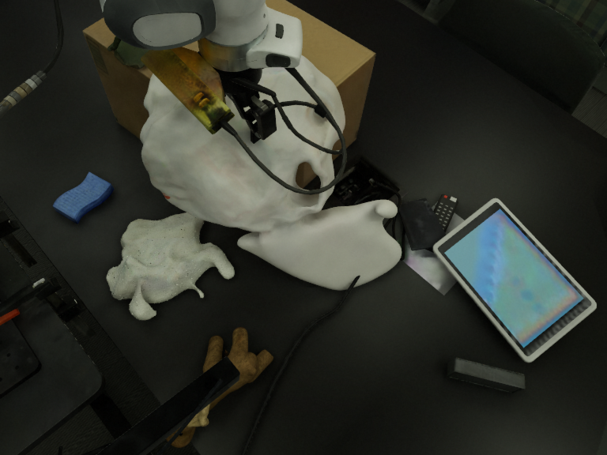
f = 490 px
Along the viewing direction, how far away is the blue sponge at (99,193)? About 41 inches from the camera.
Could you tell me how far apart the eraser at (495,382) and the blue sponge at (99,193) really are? About 35 inches, straight-line.
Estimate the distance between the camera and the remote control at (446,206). That's 43 inches.
